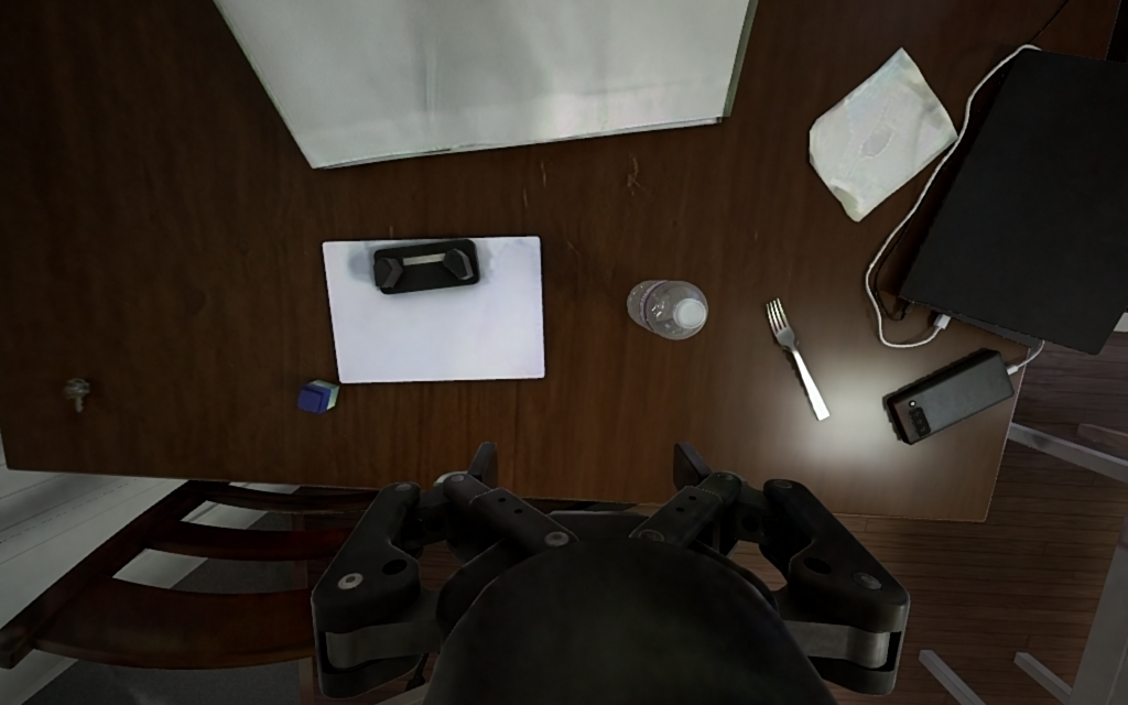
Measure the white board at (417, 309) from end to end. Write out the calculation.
Actual size ≈ 29.9 cm
Edges: (330, 312), (541, 307)
Size in the image = √((541 - 330)² + (312 - 307)²) = 211 px
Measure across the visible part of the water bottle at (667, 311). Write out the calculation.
Actual size ≈ 6.0 cm
Edges: (667, 281), (667, 338)
Size in the image = 338 - 281 = 57 px
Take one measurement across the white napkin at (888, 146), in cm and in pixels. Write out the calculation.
Actual size ≈ 14.3 cm
Edges: (846, 97), (913, 176)
Size in the image = √((913 - 846)² + (176 - 97)²) = 104 px
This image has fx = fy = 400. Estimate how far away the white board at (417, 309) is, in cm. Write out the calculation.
Depth = focal length × actual size / size in the image = 400 × 29.9 / 211 = 56.7 cm
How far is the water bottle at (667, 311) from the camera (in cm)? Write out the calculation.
Depth = focal length × actual size / size in the image = 400 × 6.0 / 57 = 42.1 cm
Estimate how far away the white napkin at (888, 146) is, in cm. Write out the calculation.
Depth = focal length × actual size / size in the image = 400 × 14.3 / 104 = 55.0 cm
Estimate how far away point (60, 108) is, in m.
0.526
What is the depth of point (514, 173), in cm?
54.2
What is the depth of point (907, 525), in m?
1.476
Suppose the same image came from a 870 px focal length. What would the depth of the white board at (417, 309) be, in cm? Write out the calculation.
Depth = focal length × actual size / size in the image = 870 × 29.9 / 211 = 123.3 cm
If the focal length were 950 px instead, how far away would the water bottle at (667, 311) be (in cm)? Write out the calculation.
Depth = focal length × actual size / size in the image = 950 × 6.0 / 57 = 100.0 cm
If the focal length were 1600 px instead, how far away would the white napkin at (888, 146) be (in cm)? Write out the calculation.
Depth = focal length × actual size / size in the image = 1600 × 14.3 / 104 = 220.0 cm
